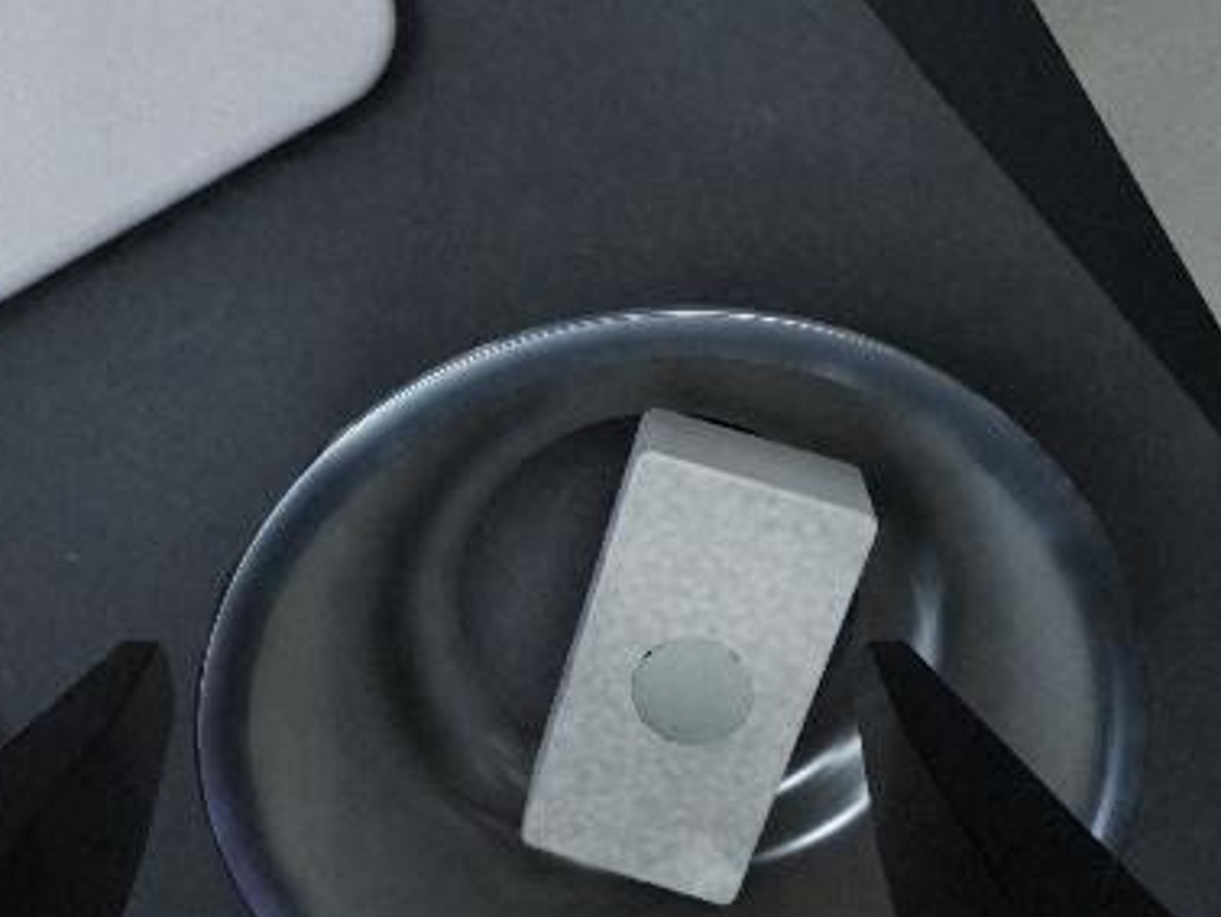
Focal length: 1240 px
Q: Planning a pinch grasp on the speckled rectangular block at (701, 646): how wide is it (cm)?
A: 3.6 cm
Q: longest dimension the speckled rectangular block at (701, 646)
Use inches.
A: 2.9 in
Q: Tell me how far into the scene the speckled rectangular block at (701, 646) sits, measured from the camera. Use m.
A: 0.184 m
